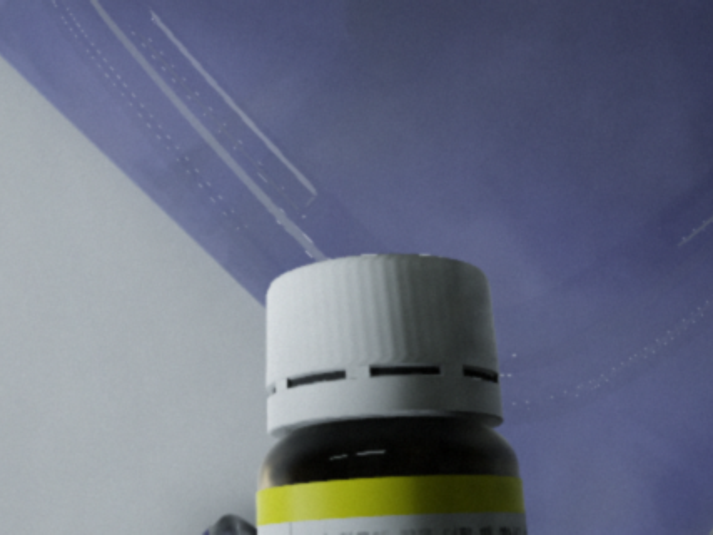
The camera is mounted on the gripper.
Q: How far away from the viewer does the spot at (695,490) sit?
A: 182 millimetres
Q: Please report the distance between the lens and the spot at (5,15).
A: 195 millimetres
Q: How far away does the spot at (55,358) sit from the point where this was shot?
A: 190 millimetres
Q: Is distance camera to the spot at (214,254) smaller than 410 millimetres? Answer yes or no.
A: yes
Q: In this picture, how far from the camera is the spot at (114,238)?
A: 192 millimetres
